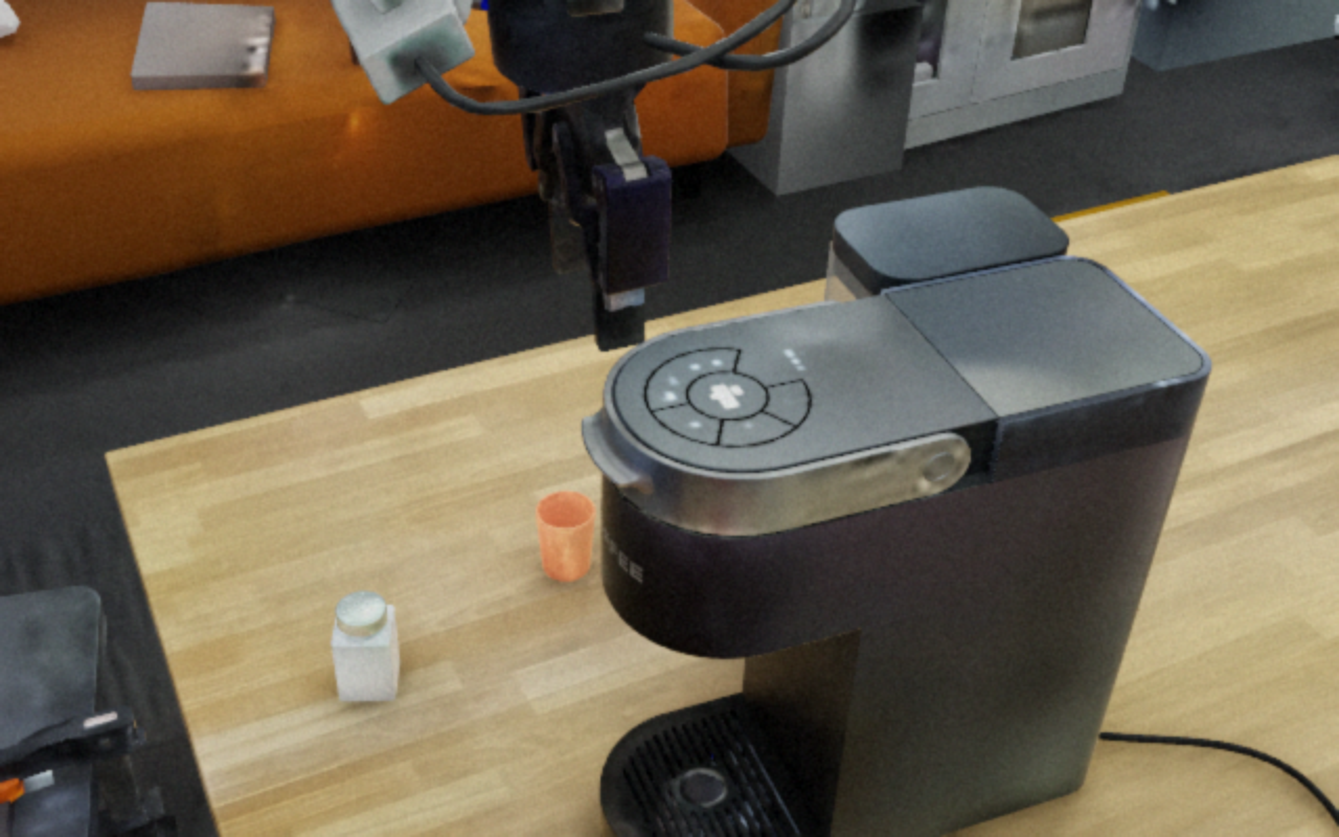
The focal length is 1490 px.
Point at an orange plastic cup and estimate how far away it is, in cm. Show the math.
Pixel: (555, 509)
Edge pixels: (565, 492), (565, 581)
Span in the image = 581 − 492 = 89 px
True span ≈ 6.1 cm
Distance from the camera = focal length × true span / span in the image = 1490 × 6.1 / 89 = 102.1 cm
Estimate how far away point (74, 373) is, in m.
2.45
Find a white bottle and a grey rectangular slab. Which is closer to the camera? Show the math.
White bottle: pixel (375, 630), depth ≈ 90.4 cm
Grey rectangular slab: pixel (195, 36), depth ≈ 241.0 cm
Comparison: 90.4 < 241.0
Closer: white bottle
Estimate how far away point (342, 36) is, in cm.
248.7
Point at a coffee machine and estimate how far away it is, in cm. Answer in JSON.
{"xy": [925, 432], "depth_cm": 66.7}
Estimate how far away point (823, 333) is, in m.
0.73
